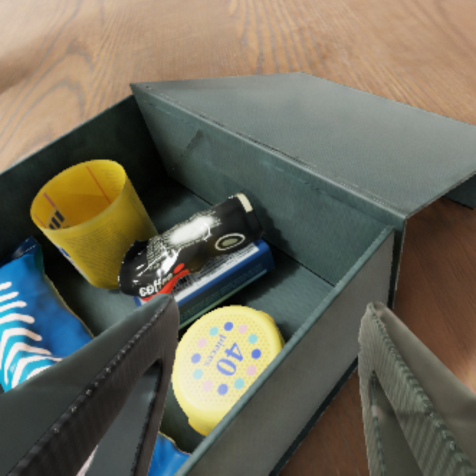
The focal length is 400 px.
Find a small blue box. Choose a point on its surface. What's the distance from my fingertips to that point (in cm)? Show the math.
Where the fingertips would meet: at (271, 316), depth ≈ 9.6 cm
Small blue box: at (227, 278), depth ≈ 21.8 cm
Ahead = object depth − fingertip depth = 21.8 − 9.6 = 12.2 cm
Right of the fingertips ≈ -2.2 cm
Down from the fingertips ≈ 1.8 cm
Straight-line distance = √(ahead² + right² + down²) = √(12.2² + (-2.2)² + 1.8²) = 12.5 cm
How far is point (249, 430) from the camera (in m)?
0.133
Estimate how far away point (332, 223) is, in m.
0.189
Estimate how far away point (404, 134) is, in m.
0.252
